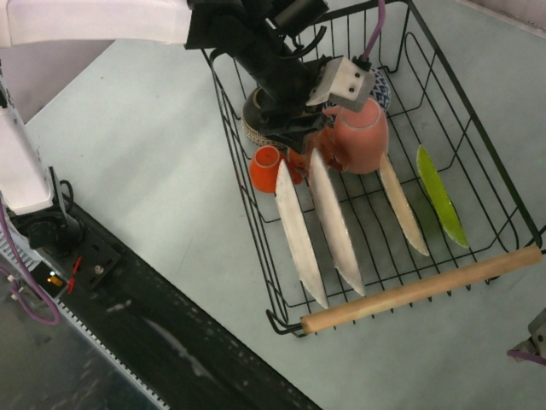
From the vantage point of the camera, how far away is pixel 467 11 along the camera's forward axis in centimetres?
91.8

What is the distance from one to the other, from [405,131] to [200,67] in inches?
15.36

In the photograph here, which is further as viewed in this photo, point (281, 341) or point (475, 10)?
point (475, 10)

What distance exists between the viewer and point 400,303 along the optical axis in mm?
518

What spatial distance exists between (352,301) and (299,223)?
10.8 cm

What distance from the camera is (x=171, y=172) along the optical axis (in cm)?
85.9

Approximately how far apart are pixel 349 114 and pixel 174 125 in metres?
0.336

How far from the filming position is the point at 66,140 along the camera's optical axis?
0.920 metres

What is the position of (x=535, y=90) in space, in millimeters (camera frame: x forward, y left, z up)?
(829, -421, 184)

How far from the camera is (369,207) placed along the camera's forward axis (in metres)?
0.782

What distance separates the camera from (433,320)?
0.698 m

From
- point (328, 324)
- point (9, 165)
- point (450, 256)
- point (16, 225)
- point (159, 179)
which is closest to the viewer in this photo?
point (328, 324)

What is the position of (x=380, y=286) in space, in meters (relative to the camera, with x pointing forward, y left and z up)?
(0.728, -0.152, -0.115)

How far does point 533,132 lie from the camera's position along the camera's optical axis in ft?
2.616

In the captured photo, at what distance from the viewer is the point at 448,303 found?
70.5 centimetres

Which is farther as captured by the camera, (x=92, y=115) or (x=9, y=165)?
(x=92, y=115)

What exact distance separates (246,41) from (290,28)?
5.7 cm

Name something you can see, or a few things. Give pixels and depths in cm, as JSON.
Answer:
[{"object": "beige plate", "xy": [397, 196], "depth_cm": 63.4}, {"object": "black dish rack", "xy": [467, 278], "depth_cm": 51.5}, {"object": "bright green plate", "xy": [444, 215], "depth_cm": 63.8}]
